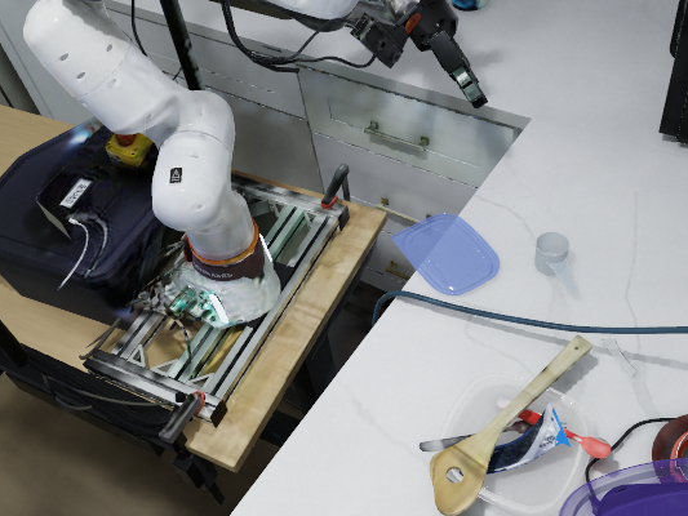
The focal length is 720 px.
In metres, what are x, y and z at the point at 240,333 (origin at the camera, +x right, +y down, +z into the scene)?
(-0.191, 0.139, 1.330)

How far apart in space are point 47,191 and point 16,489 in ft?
3.709

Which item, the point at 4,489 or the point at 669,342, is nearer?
the point at 669,342

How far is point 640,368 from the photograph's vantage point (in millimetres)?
965

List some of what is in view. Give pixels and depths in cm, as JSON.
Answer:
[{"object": "frosted measuring scoop", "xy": [546, 262], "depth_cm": 106.2}, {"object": "blue plastic lid", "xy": [442, 238], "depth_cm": 115.2}, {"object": "wooden utensil", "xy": [453, 499], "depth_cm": 83.3}, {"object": "snack bar", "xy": [502, 454], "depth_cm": 89.5}, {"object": "red spoon", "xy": [587, 444], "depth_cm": 85.7}, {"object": "small black box", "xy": [81, 190], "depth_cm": 125.0}]

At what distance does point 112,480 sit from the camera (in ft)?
6.473

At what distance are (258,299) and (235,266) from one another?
0.105 metres

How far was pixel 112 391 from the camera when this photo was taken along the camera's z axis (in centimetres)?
127.9

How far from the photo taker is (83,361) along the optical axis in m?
1.328

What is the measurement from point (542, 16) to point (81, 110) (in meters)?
1.631

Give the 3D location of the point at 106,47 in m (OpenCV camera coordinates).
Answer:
(-0.304, -0.271, 0.919)

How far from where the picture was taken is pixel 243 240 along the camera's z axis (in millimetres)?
1187

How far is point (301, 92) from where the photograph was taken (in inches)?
66.33

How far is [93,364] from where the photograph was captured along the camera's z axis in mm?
1279

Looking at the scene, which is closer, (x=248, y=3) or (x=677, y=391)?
(x=677, y=391)

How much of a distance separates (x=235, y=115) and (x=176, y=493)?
3.358 feet

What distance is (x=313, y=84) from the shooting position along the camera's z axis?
163.5 cm

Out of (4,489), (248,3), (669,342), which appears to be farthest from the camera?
(248,3)
